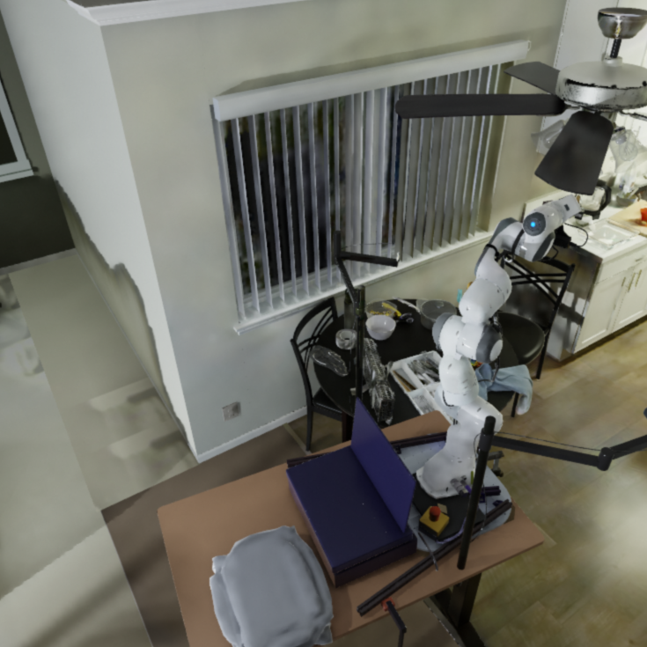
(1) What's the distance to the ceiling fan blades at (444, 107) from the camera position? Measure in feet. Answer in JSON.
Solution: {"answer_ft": 6.4}
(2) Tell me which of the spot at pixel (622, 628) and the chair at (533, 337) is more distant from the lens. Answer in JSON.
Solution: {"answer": "chair at (533, 337)"}
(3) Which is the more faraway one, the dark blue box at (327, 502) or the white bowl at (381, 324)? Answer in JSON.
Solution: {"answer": "white bowl"}
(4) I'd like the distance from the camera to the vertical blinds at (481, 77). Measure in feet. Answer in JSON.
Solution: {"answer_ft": 10.6}
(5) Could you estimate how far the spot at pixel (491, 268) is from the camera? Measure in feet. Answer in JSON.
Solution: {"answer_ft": 5.8}
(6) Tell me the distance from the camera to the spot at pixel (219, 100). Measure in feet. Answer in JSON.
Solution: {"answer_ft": 7.8}
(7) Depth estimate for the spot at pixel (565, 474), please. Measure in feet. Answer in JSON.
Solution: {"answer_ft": 11.0}
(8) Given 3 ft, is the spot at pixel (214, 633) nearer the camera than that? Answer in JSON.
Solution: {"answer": false}
